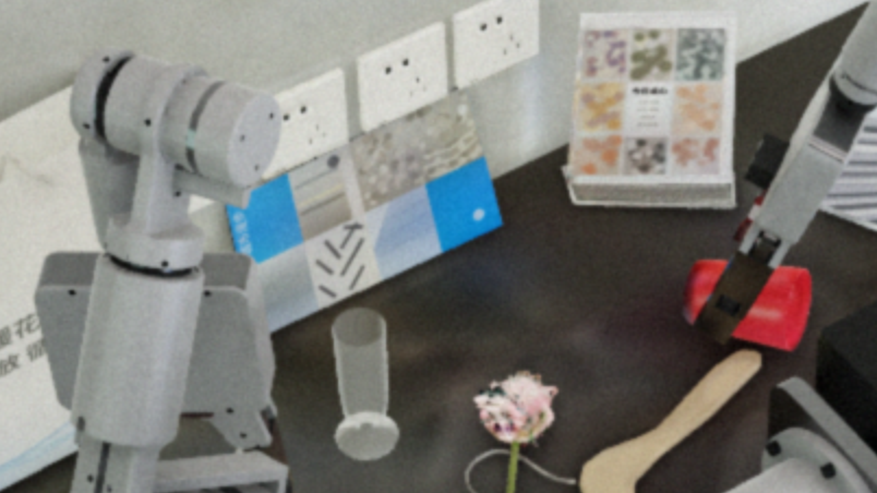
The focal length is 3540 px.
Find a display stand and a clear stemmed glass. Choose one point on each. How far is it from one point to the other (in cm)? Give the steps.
Display stand: at (618, 140), depth ≈ 324.4 cm
Clear stemmed glass: at (371, 424), depth ≈ 302.7 cm
Offset across the image ≈ 31.6 cm
Depth offset = 324.4 − 302.7 = 21.7 cm
Straight-line distance = √(offset across the image² + depth offset²) = √(31.6² + 21.7²) = 38.3 cm
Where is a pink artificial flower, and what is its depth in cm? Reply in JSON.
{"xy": [509, 404], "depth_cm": 303.3}
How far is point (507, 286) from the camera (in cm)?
319.7
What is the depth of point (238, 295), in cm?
249.4
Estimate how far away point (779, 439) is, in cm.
237.3
